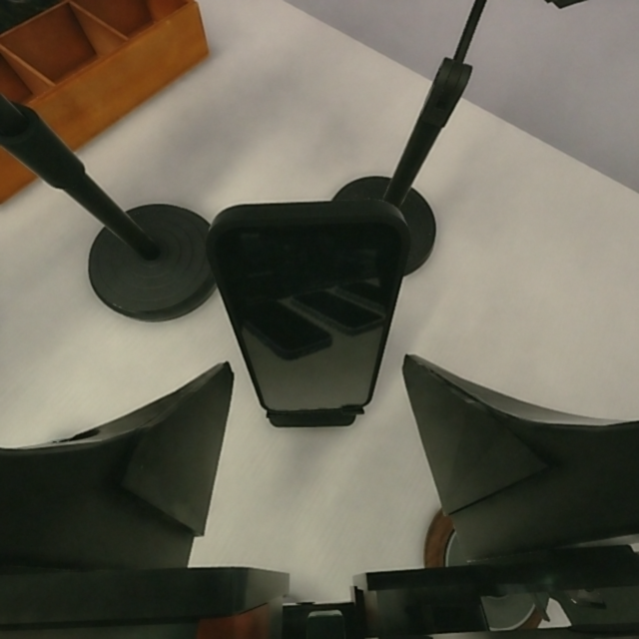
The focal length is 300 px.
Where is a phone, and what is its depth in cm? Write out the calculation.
Location: (292, 312)
Edge pixels: (225, 310), (396, 303)
Apparent size = √((396 − 225)² + (310 − 303)²) = 171 px
True size ≈ 7.5 cm
Distance = focal length × true size / apparent size = 300 × 7.5 / 171 = 13.2 cm
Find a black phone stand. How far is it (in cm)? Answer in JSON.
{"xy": [416, 213], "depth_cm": 29.7}
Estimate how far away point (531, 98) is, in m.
0.369
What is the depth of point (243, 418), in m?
0.244
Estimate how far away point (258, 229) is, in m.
0.103
